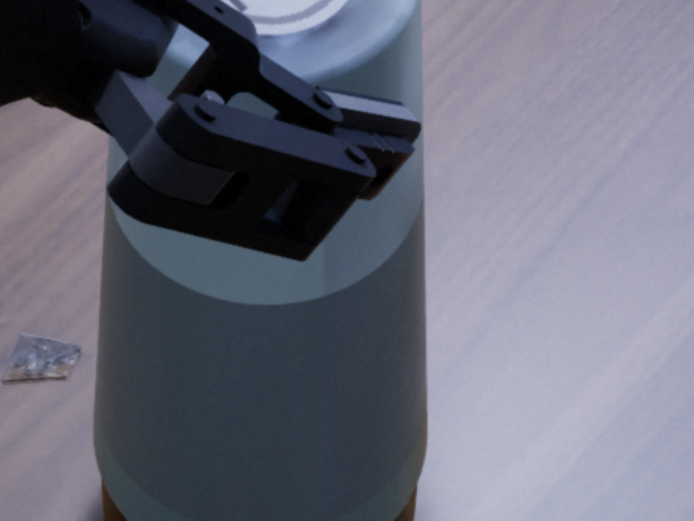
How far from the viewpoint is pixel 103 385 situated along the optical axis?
884 mm

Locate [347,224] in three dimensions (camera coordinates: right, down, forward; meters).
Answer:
(0.000, -0.008, 0.792)

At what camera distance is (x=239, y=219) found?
68.8 cm

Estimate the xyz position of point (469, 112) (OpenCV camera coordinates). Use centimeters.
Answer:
(3.7, -4.5, 103.9)

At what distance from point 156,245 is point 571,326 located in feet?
0.73

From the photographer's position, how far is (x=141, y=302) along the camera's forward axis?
0.83 metres

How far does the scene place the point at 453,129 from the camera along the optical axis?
103.5cm

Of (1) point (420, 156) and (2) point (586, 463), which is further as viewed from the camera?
(2) point (586, 463)

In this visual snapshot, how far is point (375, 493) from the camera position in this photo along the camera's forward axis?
89.2 centimetres

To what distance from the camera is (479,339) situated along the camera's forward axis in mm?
992

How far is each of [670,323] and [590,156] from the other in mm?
64

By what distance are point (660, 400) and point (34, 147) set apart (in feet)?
0.67

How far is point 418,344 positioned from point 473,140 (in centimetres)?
17.5

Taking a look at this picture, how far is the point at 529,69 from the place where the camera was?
1049mm

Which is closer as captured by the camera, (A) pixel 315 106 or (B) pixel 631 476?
(A) pixel 315 106

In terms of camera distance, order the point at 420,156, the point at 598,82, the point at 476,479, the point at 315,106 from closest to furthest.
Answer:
the point at 315,106, the point at 420,156, the point at 476,479, the point at 598,82

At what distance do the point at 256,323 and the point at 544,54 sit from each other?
265 millimetres

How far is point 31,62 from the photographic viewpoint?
66.5 cm

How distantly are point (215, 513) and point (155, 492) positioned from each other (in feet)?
0.06

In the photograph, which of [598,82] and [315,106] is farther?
[598,82]

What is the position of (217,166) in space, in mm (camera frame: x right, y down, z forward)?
(-26, -18, 673)

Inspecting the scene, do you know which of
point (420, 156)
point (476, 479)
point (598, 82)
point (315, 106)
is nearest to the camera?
point (315, 106)

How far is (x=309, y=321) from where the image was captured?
2.673 ft
